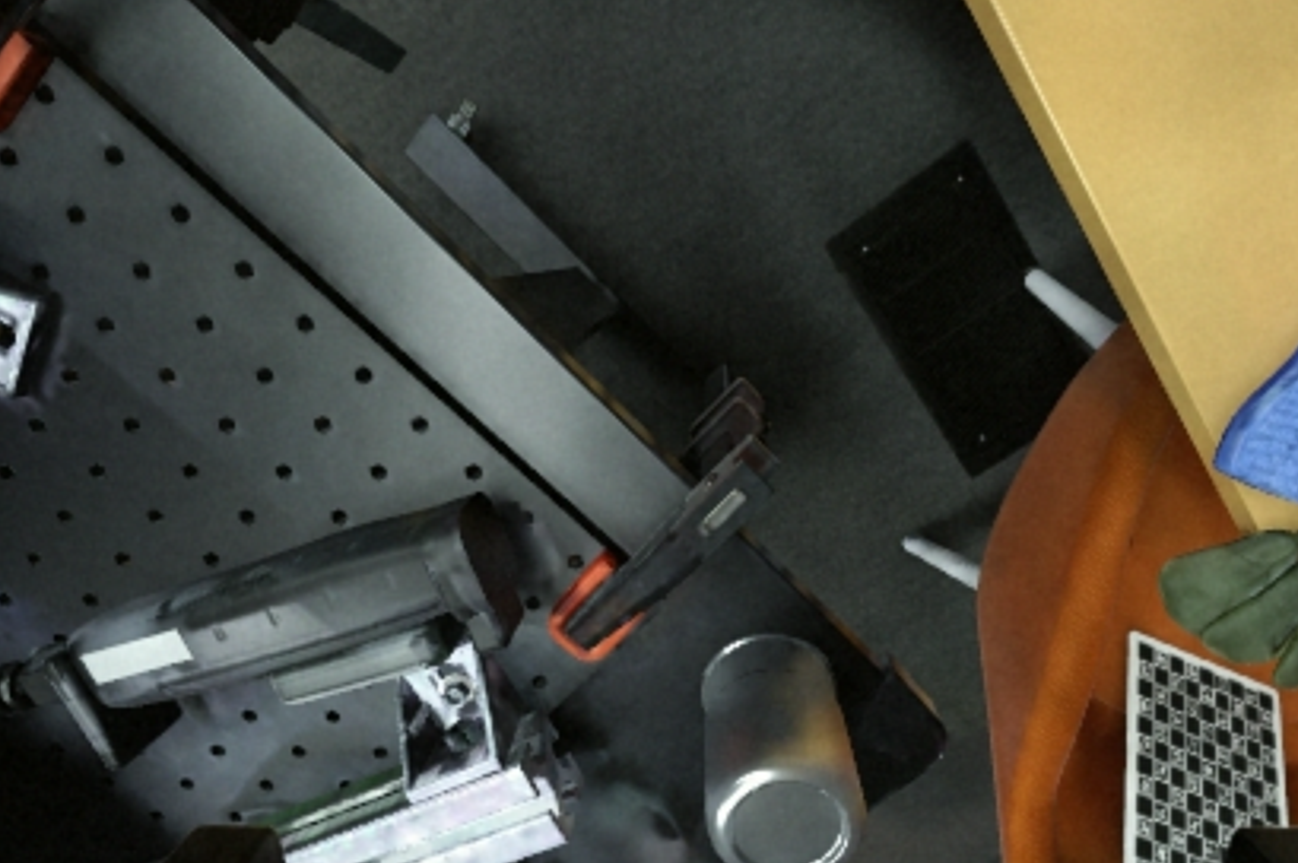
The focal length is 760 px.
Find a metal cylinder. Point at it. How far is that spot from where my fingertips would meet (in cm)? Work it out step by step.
Where the fingertips would meet: pixel (739, 817), depth ≈ 8.5 cm
Metal cylinder: pixel (807, 829), depth ≈ 25.1 cm
Forward = object depth - fingertip depth = 25.1 - 8.5 = 16.6 cm
Right of the fingertips ≈ 3.4 cm
Down from the fingertips ≈ 6.7 cm
Total distance = √(forward² + right² + down²) = √(16.6² + 3.4² + 6.7²) = 18.2 cm
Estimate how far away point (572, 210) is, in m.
1.113
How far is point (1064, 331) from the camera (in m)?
1.153
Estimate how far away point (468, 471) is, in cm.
28.7
